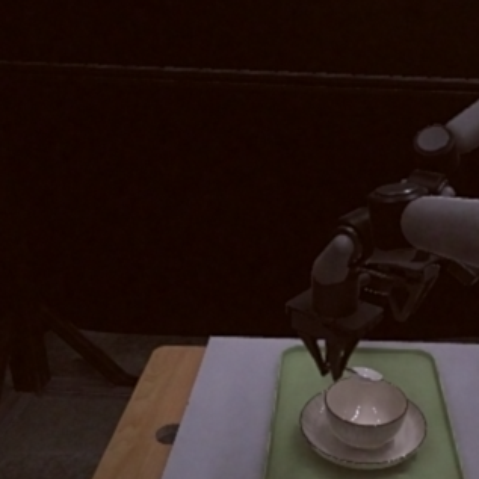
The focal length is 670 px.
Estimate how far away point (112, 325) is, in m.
2.19
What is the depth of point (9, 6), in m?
1.85
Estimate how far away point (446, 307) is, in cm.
222.4
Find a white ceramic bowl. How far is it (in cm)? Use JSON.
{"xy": [380, 417], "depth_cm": 96.9}
